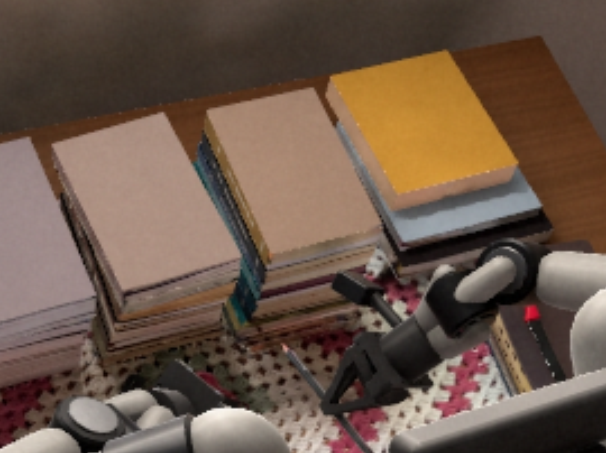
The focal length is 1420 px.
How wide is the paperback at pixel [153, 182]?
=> 0.14m
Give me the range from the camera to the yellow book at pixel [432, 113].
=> 1.80m
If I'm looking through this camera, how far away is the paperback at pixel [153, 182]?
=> 1.59m
